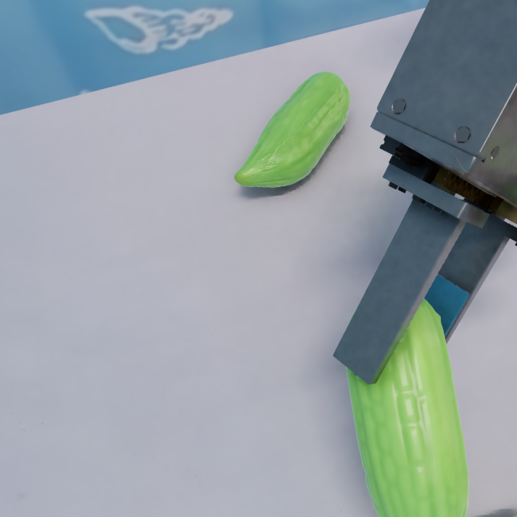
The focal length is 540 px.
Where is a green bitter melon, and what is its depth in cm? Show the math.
Location: (414, 491)
Endpoints: (359, 448), (462, 431)
Apparent size = sqrt((462 - 359)**2 + (448 - 431)**2) = 104 px
Physical size ~ 4.7 cm
Distance from the camera = focal length * physical size / apparent size = 540 * 4.7 / 104 = 24.4 cm
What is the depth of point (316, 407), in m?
0.36
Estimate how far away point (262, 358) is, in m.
0.37
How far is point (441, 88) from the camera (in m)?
0.18
